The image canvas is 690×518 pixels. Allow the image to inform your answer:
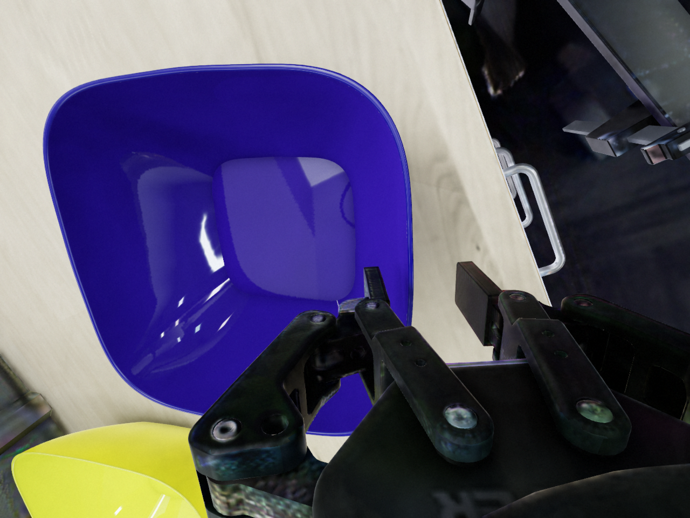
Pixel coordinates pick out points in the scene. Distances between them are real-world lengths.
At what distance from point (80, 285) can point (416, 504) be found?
0.233m

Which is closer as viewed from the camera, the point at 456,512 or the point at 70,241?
the point at 456,512

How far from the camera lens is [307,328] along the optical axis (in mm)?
113

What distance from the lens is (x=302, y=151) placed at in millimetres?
235

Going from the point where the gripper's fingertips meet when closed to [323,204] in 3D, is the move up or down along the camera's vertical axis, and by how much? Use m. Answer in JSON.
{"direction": "up", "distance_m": 0.048}

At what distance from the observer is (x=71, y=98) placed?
178 mm

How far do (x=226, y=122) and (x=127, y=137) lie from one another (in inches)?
2.36

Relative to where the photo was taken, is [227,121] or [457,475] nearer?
[457,475]

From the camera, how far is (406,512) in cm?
6.1

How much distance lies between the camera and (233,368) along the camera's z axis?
0.257m

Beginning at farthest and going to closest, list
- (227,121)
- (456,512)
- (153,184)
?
(153,184) > (227,121) > (456,512)

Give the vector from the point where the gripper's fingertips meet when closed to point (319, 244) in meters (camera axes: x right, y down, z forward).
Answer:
(-0.051, -0.021, 0.090)

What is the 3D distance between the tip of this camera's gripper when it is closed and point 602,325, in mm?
76

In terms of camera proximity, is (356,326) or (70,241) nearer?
(356,326)

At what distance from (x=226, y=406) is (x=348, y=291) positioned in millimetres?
189

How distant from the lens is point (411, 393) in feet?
0.261

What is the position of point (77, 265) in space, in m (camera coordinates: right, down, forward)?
(-0.157, 0.004, 0.217)

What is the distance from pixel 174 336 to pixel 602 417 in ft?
0.862

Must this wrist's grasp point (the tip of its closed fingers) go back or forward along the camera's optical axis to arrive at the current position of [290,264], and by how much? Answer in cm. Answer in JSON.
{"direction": "forward", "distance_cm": 10.1}

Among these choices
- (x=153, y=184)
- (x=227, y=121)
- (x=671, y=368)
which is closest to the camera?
(x=671, y=368)

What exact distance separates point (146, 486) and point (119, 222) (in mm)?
348

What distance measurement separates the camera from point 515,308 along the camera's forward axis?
117 mm

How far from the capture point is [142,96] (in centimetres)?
18.5

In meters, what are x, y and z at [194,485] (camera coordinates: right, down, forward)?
(-0.116, 0.175, 0.285)

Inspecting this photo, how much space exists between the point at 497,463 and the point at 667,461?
0.100 feet

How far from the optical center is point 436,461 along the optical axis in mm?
70

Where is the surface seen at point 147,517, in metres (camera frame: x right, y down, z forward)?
(-0.221, 0.288, 0.413)
